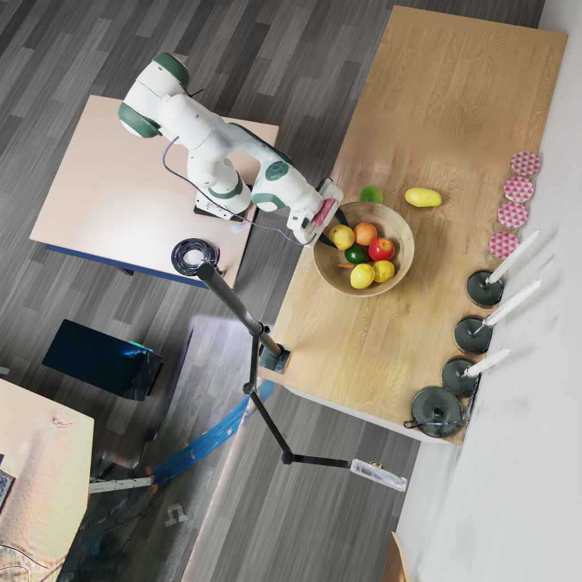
Can you tell how far the yellow lemon at (365, 273) is from the camera?
=> Around 1.37 m.
The dark green fruit at (360, 254): more than 0.78 m from the lens or not? (yes/no)
=> Yes.
How far is the yellow mango at (424, 198) from me, looking through this camera?
=> Around 1.52 m.
